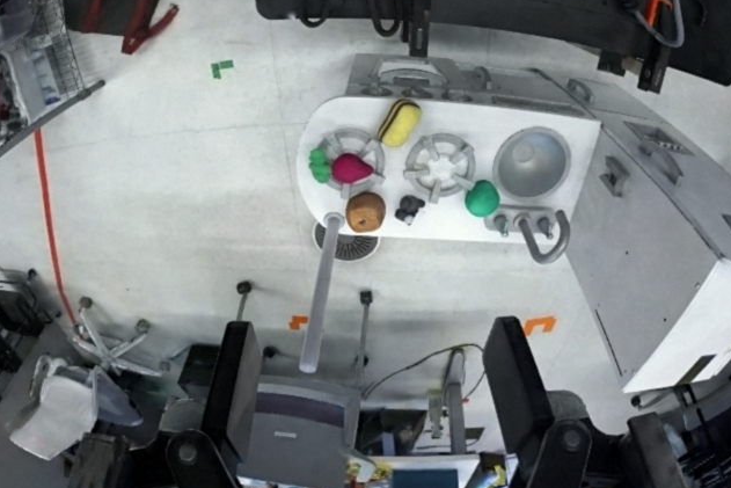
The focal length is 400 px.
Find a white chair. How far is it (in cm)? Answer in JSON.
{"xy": [93, 402], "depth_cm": 147.0}
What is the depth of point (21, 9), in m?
0.778
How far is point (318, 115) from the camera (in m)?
0.686
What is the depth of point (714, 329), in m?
0.413
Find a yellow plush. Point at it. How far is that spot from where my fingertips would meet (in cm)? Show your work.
Where the fingertips would meet: pixel (371, 318), depth ≈ 12.3 cm
Yellow plush: pixel (404, 113), depth ≈ 62.0 cm
Forward = object depth - fingertip depth = 62.0 - 12.3 = 49.7 cm
Right of the fingertips ≈ 8.5 cm
Down from the fingertips ≈ -21.2 cm
Straight-line distance = √(forward² + right² + down²) = √(49.7² + 8.5² + (-21.2)²) = 54.7 cm
